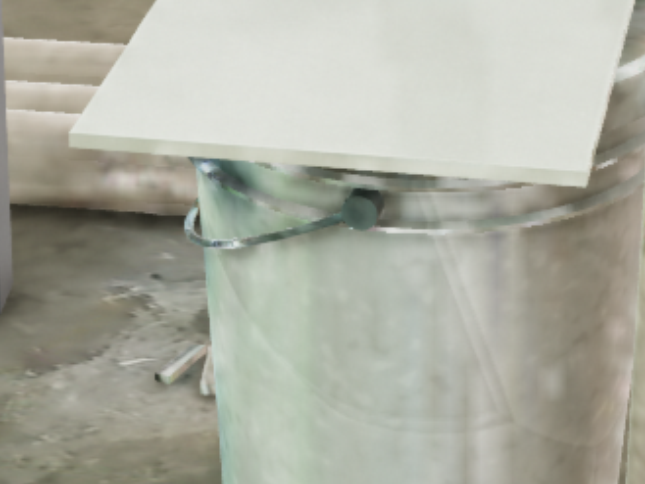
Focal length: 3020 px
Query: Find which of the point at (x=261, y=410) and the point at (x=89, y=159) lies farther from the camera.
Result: point at (x=89, y=159)
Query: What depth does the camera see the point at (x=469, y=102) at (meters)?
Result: 1.69
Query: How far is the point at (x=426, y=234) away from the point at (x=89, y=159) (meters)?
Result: 0.68
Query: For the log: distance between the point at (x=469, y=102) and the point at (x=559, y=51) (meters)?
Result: 0.09
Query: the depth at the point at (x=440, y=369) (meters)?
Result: 1.81
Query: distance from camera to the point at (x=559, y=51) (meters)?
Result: 1.75
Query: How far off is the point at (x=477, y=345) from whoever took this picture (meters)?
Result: 1.80
